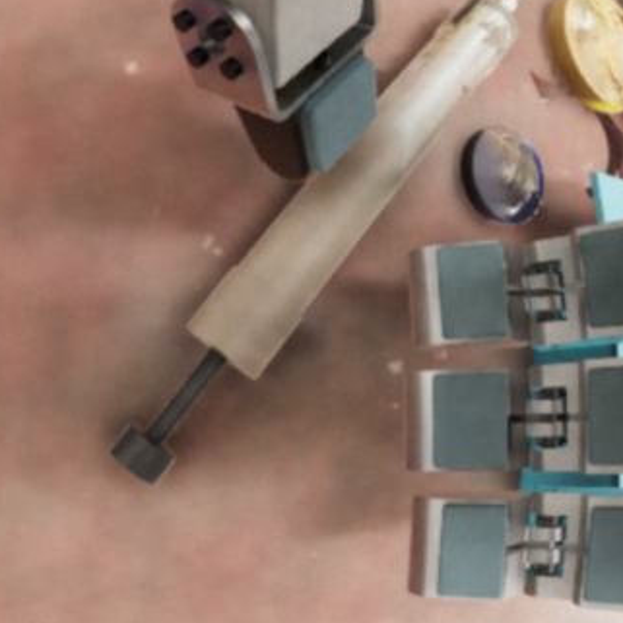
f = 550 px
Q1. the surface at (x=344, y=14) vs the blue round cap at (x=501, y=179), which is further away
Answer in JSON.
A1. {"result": "blue round cap at (x=501, y=179)"}

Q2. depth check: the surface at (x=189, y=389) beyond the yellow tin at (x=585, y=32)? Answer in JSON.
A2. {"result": false}

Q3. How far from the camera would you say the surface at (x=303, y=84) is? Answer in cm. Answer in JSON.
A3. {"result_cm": 9.6}

